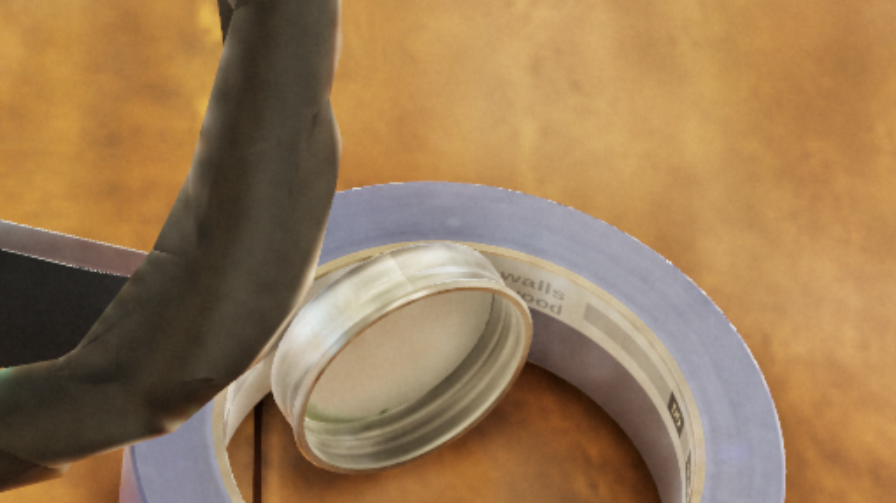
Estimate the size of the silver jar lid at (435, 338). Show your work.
Physical size ≈ 4.4 cm
Edge pixels: (284, 414), (520, 296)
Size in the image = √((520 - 284)² + (414 - 296)²) = 264 px
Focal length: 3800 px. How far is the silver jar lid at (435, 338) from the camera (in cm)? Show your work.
Distance = focal length × physical size / size in the image = 3800 × 4.4 / 264 = 63.3 cm
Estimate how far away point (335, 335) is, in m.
0.619
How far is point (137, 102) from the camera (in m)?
0.691
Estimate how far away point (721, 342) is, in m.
0.643
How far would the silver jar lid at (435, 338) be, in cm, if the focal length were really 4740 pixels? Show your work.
Distance = focal length × physical size / size in the image = 4740 × 4.4 / 264 = 79.0 cm
